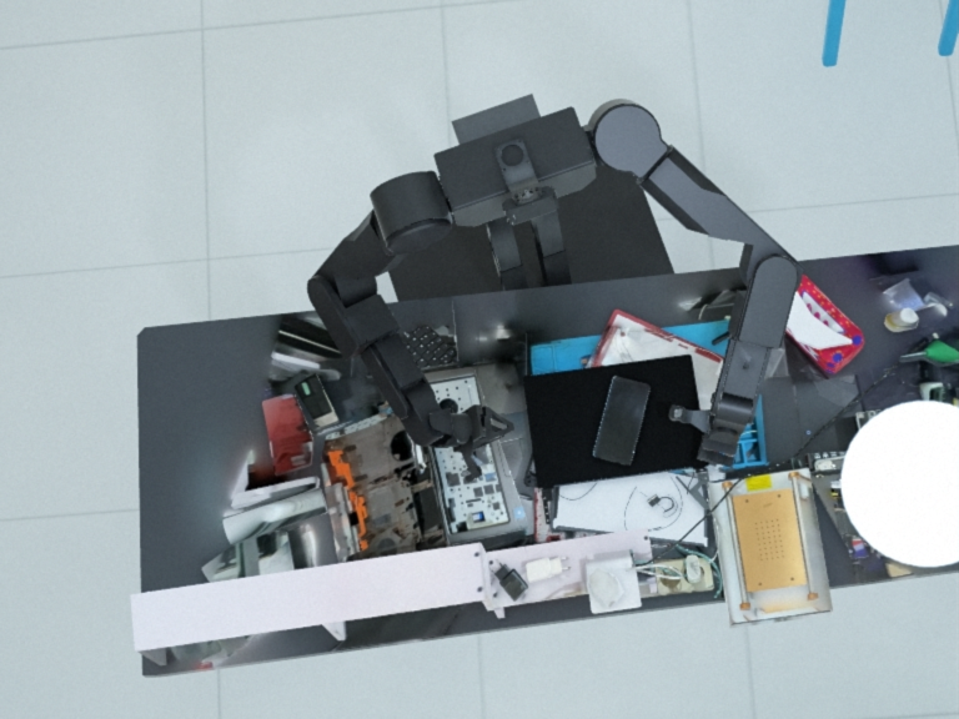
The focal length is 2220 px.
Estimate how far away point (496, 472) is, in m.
4.347
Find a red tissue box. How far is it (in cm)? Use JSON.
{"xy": [842, 345], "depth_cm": 429.2}
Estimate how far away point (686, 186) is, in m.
3.895
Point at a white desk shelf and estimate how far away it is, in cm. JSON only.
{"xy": [230, 604], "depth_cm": 414.2}
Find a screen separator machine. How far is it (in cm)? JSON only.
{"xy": [753, 528], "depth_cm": 418.3}
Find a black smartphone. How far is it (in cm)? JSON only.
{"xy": [631, 415], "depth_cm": 433.5}
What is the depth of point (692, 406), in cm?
434.2
